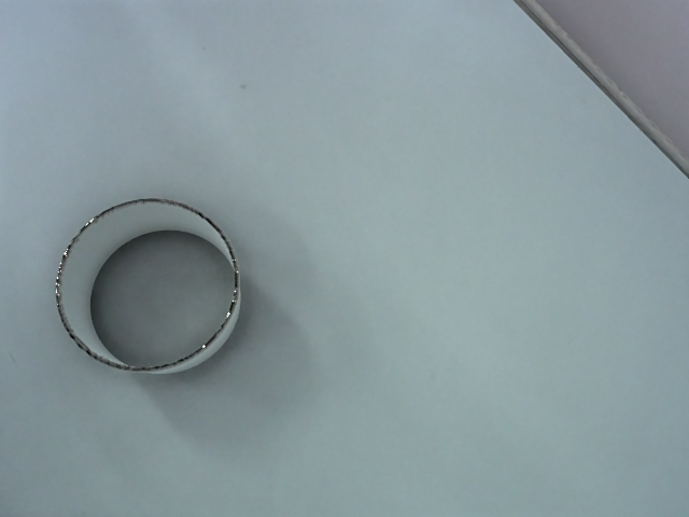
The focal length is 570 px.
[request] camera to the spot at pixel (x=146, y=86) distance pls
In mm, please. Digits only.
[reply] 279
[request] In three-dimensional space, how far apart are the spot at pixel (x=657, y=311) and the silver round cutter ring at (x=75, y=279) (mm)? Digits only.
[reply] 267
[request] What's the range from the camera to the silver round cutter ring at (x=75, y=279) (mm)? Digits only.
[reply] 230
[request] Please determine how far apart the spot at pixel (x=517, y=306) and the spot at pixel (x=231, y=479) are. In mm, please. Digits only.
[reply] 151
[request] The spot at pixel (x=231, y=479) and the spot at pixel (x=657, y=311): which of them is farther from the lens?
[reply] spot at pixel (x=657, y=311)
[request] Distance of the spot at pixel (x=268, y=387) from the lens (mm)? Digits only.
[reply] 250
